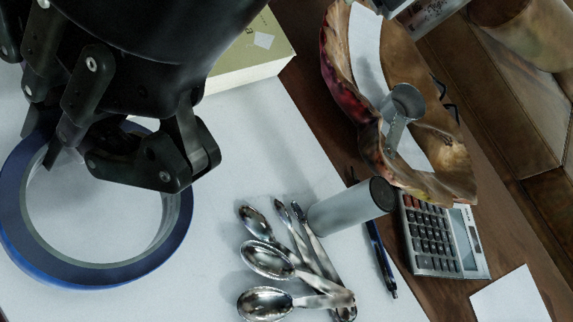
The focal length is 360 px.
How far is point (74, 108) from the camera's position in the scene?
142 mm

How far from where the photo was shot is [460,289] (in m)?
0.450

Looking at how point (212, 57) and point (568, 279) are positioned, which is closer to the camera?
point (212, 57)

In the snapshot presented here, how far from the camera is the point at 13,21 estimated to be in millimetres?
160

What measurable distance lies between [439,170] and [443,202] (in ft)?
0.317

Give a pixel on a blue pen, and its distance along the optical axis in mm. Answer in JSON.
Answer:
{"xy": [380, 259], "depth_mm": 369}

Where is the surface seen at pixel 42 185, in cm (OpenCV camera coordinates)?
(-14.9, 1.5, 22.3)

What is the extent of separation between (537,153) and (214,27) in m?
1.187

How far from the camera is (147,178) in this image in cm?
14.4

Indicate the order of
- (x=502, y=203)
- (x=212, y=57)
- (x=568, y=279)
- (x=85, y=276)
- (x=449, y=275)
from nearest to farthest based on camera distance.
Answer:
(x=212, y=57)
(x=85, y=276)
(x=449, y=275)
(x=502, y=203)
(x=568, y=279)

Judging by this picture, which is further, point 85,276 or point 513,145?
point 513,145

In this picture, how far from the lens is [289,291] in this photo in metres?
0.299

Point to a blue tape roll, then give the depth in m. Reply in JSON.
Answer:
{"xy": [15, 237], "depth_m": 0.160}

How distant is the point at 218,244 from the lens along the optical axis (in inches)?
10.93

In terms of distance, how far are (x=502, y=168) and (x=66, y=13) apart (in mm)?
1240

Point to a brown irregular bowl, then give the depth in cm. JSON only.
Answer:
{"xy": [438, 121], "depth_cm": 52.6}

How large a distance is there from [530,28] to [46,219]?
1132 millimetres

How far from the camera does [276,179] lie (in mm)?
339

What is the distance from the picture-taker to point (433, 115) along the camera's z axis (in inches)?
20.78

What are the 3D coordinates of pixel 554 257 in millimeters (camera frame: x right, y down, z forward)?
(817, 294, 1108)

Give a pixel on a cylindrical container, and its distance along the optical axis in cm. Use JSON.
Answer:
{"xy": [379, 194], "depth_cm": 28.9}

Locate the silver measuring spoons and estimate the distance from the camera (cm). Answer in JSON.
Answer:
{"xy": [332, 297], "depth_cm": 31.0}
